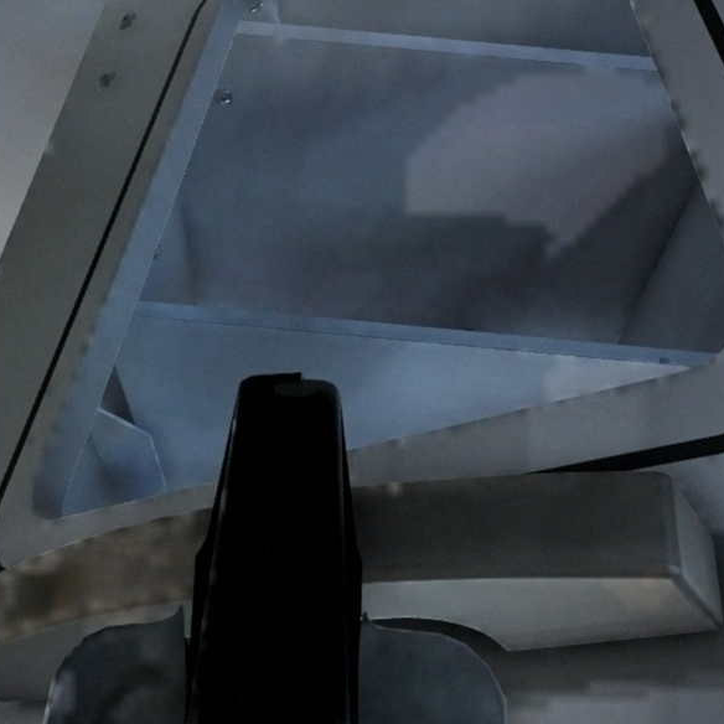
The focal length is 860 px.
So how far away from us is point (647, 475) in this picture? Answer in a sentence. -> Point (647, 475) lies at roughly 9.4 cm from the camera.
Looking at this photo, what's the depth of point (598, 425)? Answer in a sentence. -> Point (598, 425) has a depth from the camera of 12.1 cm.
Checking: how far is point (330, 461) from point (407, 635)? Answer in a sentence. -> Point (330, 461) and point (407, 635) are 1.7 cm apart.
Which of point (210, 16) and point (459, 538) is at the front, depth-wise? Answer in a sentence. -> For point (210, 16) versus point (459, 538), closer to the camera is point (459, 538).
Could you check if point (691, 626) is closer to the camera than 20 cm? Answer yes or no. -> yes
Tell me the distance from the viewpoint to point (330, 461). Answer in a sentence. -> Measured from the camera, point (330, 461) is 8.0 cm away.
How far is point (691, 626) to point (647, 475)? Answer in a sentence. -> distance from point (691, 626) to point (647, 475) is roughly 1.9 cm
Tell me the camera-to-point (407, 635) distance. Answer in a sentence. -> The camera is separated from point (407, 635) by 7.0 cm.
